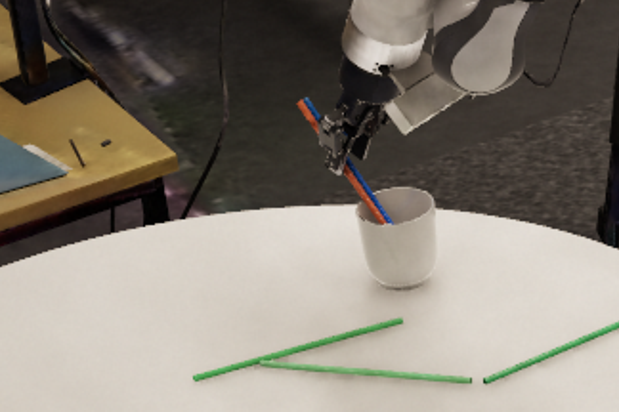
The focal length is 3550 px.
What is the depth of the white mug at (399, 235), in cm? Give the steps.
Actual span ~ 12.1 cm
Edge pixels: (392, 189), (408, 289)
Span in pixels = sqrt((408 - 392)**2 + (289 - 189)**2) = 101 px
Distance from the camera = focal length * actual span / span in pixels = 3550 * 12.1 / 101 = 425.3 cm
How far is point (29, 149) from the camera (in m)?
4.559
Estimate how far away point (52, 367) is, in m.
4.052
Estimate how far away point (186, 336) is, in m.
4.073
